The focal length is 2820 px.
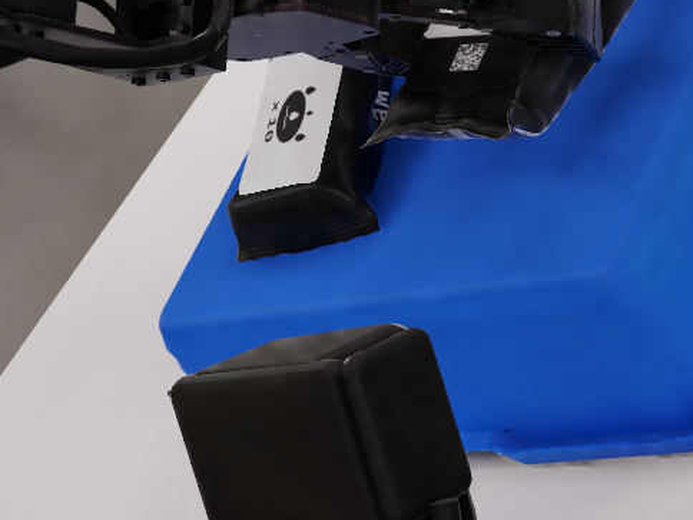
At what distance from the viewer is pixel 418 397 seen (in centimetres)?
50.3

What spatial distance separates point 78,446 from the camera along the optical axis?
4.530 feet

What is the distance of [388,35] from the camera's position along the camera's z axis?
107.2 cm

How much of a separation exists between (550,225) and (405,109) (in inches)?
2.85

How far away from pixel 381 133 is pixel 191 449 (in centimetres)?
55.3

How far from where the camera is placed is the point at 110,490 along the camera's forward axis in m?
1.334

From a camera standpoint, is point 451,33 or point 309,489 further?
point 451,33

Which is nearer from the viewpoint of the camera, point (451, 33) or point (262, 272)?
point (451, 33)

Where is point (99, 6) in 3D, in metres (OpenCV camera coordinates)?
(-0.082, -0.084, 0.936)

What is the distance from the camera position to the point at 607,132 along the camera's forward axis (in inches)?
43.13

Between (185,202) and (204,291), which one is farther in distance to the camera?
(185,202)

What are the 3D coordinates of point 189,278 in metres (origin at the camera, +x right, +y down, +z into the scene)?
(-0.069, 0.008, 1.241)

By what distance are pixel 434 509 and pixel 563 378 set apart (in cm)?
59.8

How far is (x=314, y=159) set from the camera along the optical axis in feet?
3.855

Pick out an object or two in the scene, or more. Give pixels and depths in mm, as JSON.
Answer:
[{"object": "black packet", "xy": [514, 85], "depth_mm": 1036}]

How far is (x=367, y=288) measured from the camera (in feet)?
3.738

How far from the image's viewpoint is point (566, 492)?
1108 millimetres

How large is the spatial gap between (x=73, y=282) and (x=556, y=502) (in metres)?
0.453
